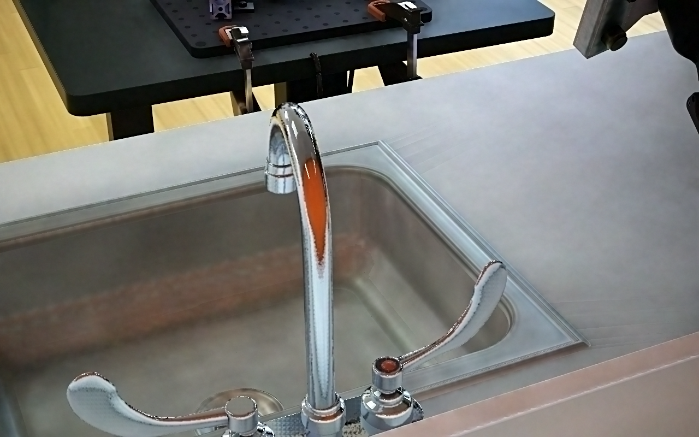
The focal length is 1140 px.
How far off is the faucet spout seen at 297,138 from whoever took this picture? Report lengths in cm. Answer in JSON.
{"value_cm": 64.9}

How far off is the faucet handle seen at 96,410 from whoever took this picture? Report lengths in cm. Answer in JSON.
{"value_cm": 68.3}

How far off is the spot at 58,357 from whoever took this picture? Report lengths in cm. Answer in JSON.
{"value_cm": 103.1}

How far off is the spot at 327,55 from whoever took this picture? Report lengths in cm. Answer in JSON.
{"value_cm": 129.7}

How far off is the spot at 170,305 from whoever took this picture? Report lengths in cm. Answer in JSON.
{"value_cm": 107.6}

